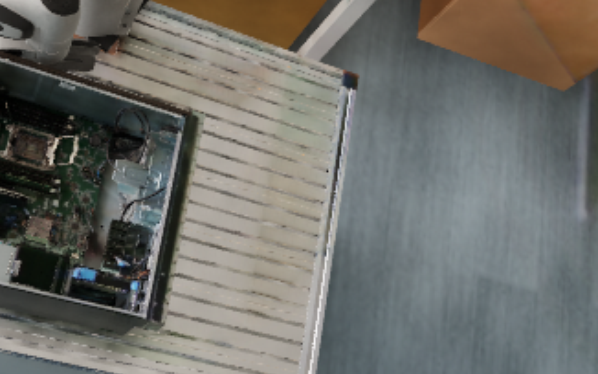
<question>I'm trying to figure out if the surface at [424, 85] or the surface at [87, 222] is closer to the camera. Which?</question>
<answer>the surface at [87, 222]</answer>
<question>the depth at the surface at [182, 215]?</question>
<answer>5.8 ft</answer>
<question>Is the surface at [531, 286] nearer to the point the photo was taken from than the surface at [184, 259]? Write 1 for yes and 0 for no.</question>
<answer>0</answer>
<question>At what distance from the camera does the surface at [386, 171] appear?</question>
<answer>10.5 ft</answer>
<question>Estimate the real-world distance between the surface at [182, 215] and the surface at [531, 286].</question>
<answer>6.1 ft</answer>
